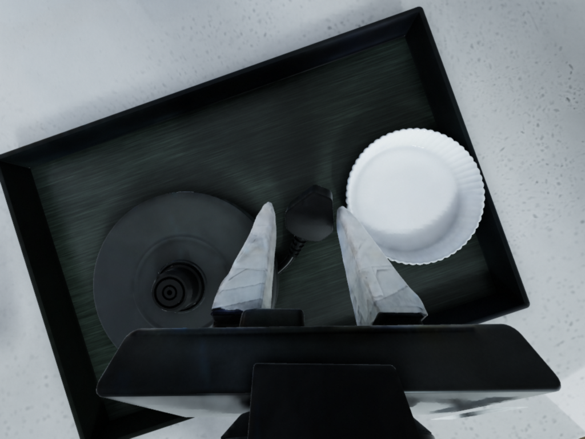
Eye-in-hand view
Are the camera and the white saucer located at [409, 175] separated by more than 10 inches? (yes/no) No
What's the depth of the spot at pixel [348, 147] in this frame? About 6.2 inches
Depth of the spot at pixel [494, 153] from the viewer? About 6.2 inches
